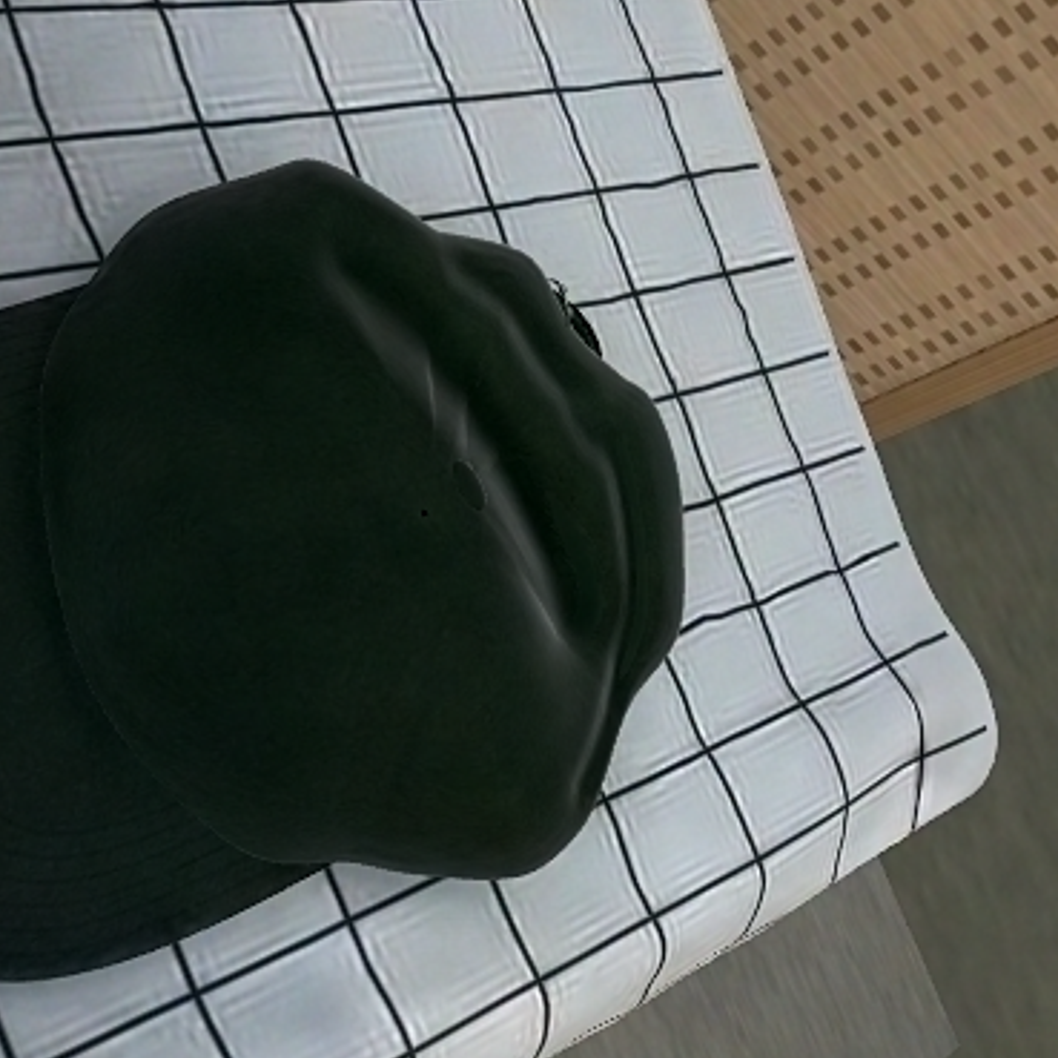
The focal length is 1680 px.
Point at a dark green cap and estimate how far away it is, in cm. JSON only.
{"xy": [27, 554], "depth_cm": 39.1}
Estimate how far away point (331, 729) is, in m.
0.385
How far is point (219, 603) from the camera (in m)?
0.367
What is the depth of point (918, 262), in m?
1.090
